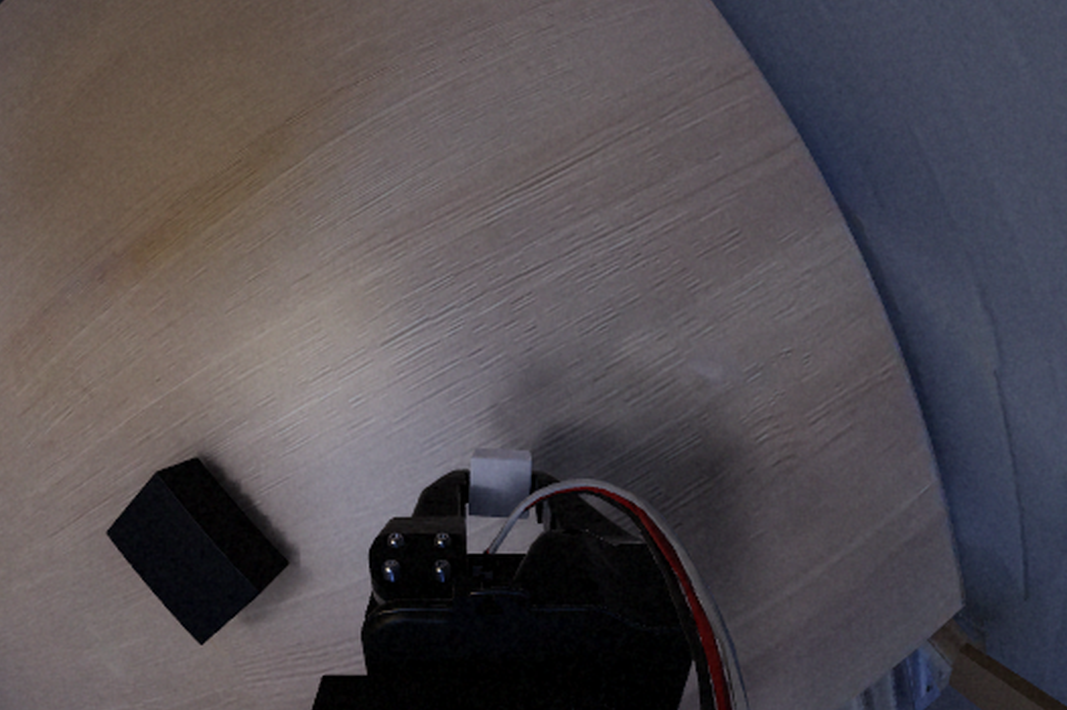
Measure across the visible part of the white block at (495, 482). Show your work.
Actual size ≈ 2.0 cm
Edge pixels: (468, 482), (531, 482)
Size in the image = 531 - 468 = 63 px
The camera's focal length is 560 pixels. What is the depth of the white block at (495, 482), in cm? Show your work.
Depth = focal length * actual size / size in the image = 560 * 2.0 / 63 = 17.8 cm
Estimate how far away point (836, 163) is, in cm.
29.7
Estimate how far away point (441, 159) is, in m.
0.249
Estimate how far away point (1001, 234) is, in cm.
19.0
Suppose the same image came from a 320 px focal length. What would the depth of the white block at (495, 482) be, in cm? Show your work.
Depth = focal length * actual size / size in the image = 320 * 2.0 / 63 = 10.2 cm
